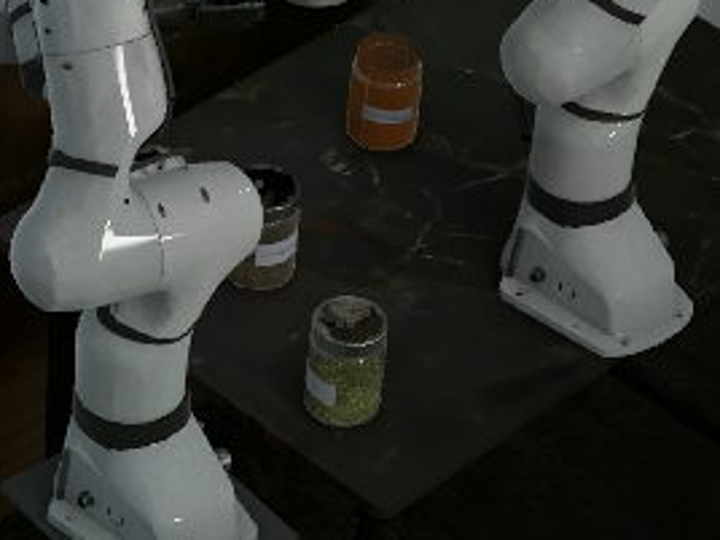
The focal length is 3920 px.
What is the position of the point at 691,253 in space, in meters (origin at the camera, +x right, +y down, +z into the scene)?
(0.369, -0.018, 4.364)

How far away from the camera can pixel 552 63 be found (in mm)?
4012

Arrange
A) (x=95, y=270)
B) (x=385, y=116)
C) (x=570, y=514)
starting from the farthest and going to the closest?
1. (x=570, y=514)
2. (x=385, y=116)
3. (x=95, y=270)

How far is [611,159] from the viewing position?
4165 millimetres

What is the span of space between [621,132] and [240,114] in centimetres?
53.9

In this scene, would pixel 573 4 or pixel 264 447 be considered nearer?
pixel 573 4

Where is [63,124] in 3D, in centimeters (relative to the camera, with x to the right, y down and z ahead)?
(-28.2, -13.8, 372.8)

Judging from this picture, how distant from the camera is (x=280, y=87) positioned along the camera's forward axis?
4538 mm

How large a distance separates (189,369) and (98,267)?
1.492 feet

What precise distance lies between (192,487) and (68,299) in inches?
10.97

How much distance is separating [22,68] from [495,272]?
1.893 feet

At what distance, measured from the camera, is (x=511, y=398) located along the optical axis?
4156 mm

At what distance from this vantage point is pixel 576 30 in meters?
4.01

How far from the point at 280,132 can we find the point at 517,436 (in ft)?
2.81

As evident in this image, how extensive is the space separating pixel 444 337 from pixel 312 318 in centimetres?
22.1

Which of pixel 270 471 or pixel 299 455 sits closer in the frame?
pixel 299 455

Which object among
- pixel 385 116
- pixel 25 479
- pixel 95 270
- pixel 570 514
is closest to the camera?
pixel 95 270

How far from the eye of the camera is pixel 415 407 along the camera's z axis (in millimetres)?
4134

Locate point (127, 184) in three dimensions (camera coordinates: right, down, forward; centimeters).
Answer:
(-22.1, -8.2, 372.9)

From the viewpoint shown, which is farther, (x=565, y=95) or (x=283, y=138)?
(x=283, y=138)

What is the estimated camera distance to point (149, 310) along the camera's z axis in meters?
3.83

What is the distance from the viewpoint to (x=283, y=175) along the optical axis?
13.872 feet

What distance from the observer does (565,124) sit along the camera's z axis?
4150 millimetres
